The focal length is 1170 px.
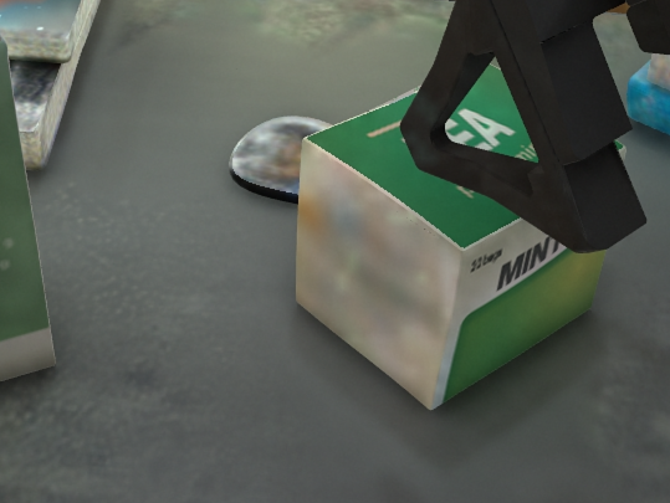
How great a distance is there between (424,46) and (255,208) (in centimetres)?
15.0

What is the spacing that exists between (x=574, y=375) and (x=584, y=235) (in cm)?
15.7

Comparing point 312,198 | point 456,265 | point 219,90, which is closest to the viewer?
point 456,265

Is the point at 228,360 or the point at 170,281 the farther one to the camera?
the point at 170,281

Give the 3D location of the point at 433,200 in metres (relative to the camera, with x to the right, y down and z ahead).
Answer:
(0.030, -0.015, 0.353)

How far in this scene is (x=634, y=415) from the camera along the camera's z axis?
39.1 centimetres

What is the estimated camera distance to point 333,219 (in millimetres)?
379

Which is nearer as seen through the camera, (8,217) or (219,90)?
(8,217)

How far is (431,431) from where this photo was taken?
1.250 feet

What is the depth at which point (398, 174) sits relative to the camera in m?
0.361

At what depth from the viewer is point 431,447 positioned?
0.376 m

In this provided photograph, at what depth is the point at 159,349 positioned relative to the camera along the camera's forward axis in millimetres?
403

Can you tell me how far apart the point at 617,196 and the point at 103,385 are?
19.8cm

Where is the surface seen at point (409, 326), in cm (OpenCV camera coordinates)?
(2.4, 2.4, 37.6)

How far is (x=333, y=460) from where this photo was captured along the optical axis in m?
0.370

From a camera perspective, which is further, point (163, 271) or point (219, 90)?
point (219, 90)

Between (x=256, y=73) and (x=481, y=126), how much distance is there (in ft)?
0.587

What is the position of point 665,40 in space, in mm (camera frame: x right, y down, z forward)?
(105, -67, 369)

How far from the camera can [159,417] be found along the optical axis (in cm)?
38.0

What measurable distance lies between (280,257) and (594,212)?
7.89 inches

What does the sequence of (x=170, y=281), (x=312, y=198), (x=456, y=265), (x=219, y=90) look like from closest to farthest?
(x=456, y=265) → (x=312, y=198) → (x=170, y=281) → (x=219, y=90)

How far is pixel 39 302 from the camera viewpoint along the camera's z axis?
371mm

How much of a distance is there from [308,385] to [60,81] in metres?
0.184
